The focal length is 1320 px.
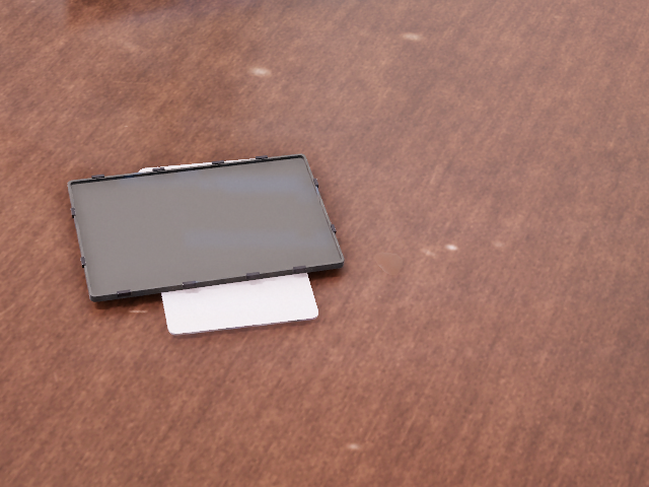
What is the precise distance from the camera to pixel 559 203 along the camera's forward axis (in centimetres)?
54.3

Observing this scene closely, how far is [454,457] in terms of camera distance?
452mm

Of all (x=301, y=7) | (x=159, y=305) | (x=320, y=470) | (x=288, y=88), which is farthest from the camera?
(x=301, y=7)

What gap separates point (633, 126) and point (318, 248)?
165 millimetres

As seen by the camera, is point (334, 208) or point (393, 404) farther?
point (334, 208)

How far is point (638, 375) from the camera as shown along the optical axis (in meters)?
0.484

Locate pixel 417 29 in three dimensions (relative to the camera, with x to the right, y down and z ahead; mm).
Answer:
(43, -99, 614)

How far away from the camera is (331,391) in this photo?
0.466m

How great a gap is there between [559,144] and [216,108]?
14.7 centimetres

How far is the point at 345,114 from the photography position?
0.568 m

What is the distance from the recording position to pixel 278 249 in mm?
504

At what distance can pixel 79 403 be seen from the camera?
1.482ft

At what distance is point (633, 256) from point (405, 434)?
133 millimetres

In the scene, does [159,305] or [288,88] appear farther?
[288,88]

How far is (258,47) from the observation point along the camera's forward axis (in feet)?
1.949

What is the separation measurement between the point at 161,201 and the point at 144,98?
6.6cm

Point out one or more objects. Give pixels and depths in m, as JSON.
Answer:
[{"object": "white card", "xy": [258, 304], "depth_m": 0.487}, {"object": "dark rectangular slab", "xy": [192, 231], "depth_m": 0.506}]

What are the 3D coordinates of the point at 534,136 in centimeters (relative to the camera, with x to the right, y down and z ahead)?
(9.1, -4.6, 57.0)
